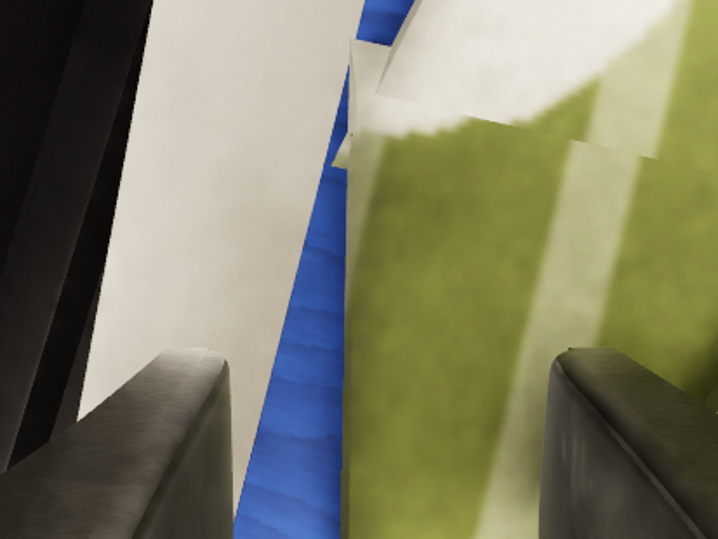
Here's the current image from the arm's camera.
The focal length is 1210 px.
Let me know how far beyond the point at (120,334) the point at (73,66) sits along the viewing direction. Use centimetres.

Approximately 53.6 centimeters.

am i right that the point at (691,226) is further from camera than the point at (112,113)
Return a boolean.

False

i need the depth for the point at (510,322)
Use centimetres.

Approximately 12.3 centimeters.

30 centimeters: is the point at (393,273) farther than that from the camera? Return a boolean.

False

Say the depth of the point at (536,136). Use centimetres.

Approximately 12.4 centimeters.

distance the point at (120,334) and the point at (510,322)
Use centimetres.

Approximately 11.0 centimeters.

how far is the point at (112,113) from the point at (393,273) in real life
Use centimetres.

Approximately 64.8 centimeters.

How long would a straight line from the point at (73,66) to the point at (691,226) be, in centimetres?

Approximately 67.7 centimeters.

